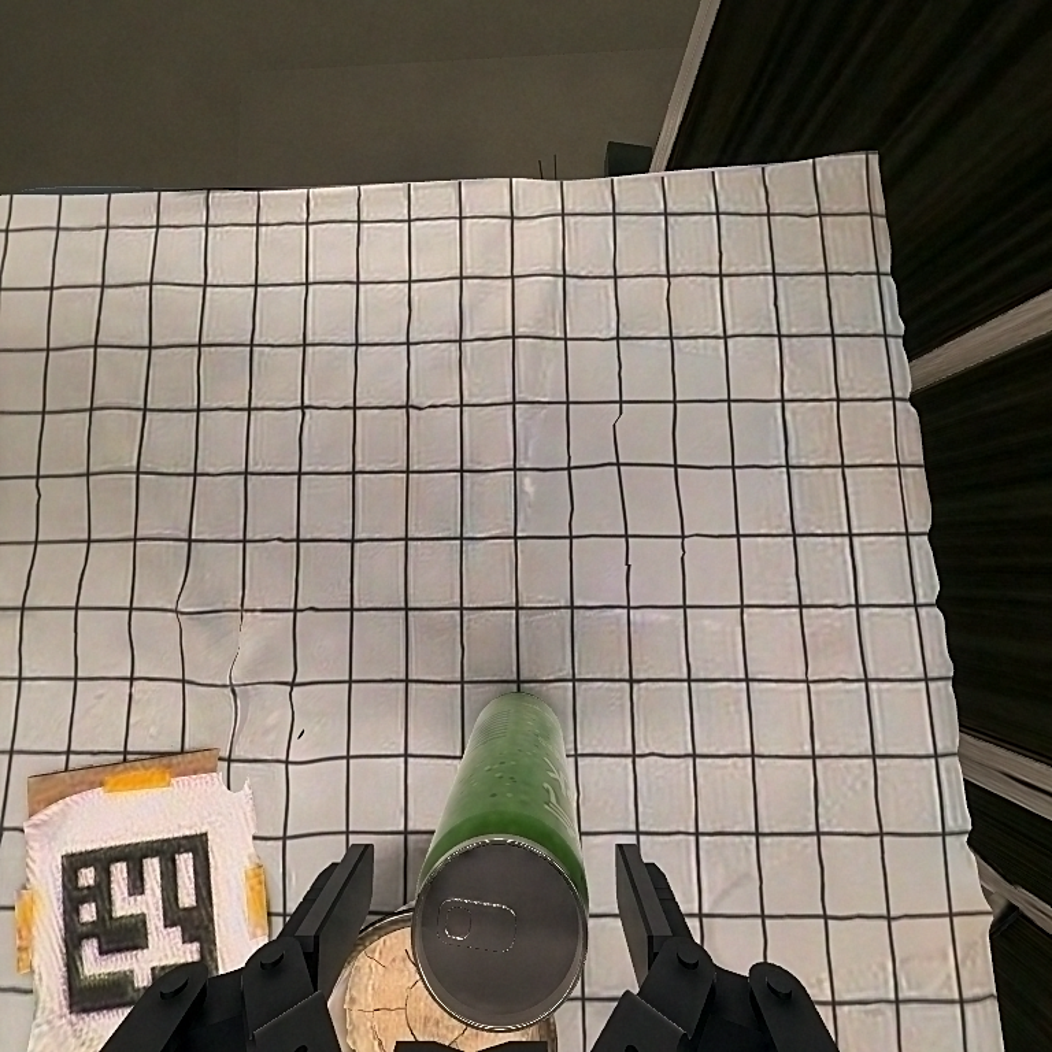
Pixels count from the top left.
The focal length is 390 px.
Quick one: depth of the green drink can at [470, 949] (millimeters)? Just the number.
119

Determine the physical width of the green drink can at [470, 949]. (Unit: millimeters) Just the number.
51

